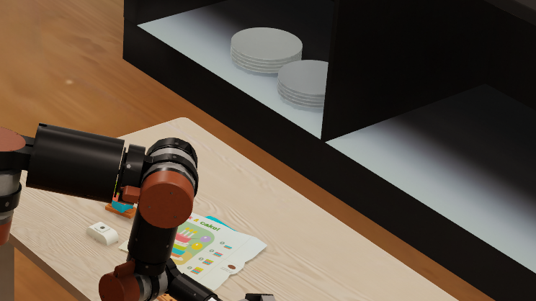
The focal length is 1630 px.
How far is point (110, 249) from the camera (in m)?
3.29
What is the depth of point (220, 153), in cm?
367.1
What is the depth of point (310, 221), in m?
3.45
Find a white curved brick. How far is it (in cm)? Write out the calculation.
Position in the image: (108, 234)
Endpoints: (91, 226), (116, 241)
Size in pixels = sqrt((116 - 91)^2 + (241 - 226)^2) = 29 px
Physical size ≈ 6.1 cm
Distance from the camera = focal length * physical size / size in pixels = 1630 * 6.1 / 29 = 342.9 cm
